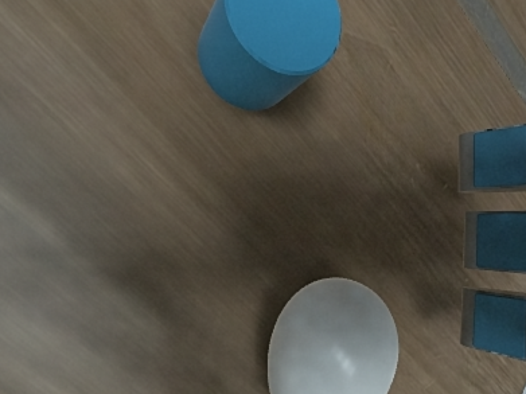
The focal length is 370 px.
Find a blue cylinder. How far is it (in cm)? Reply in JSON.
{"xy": [254, 46], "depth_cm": 11.7}
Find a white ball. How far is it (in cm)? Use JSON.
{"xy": [326, 383], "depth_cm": 11.9}
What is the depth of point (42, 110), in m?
0.13
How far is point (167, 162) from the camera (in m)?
0.14
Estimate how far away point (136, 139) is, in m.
0.14
